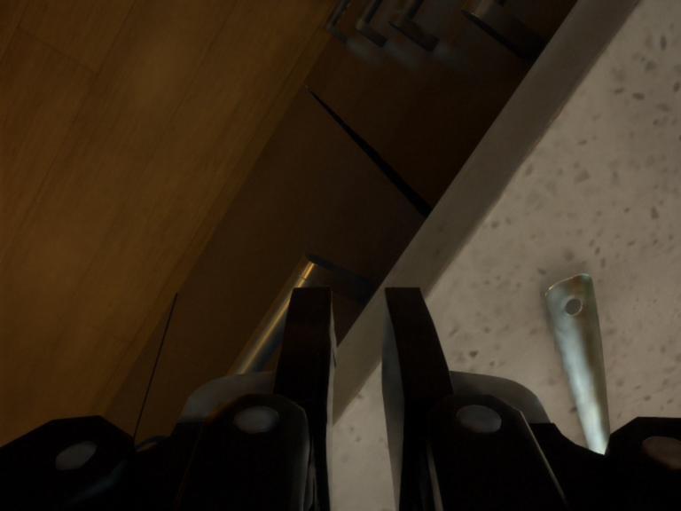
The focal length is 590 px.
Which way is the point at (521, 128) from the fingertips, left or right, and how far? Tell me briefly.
0.054 metres right, more or less.
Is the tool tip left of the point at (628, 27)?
yes
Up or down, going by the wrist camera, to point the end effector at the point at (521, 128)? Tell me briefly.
Up, in its own frame.
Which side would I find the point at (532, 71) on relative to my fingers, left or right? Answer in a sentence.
I'd say right.
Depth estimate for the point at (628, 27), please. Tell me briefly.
0.164 metres, roughly.
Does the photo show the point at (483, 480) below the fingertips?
Yes.
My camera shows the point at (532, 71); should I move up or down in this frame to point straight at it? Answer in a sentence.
Move the hand up.
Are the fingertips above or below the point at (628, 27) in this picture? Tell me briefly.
The fingertips appear below the point at (628, 27) in the picture.
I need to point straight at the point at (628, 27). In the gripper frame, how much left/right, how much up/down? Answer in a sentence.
The gripper should go 0.077 metres right and 0.056 metres up.
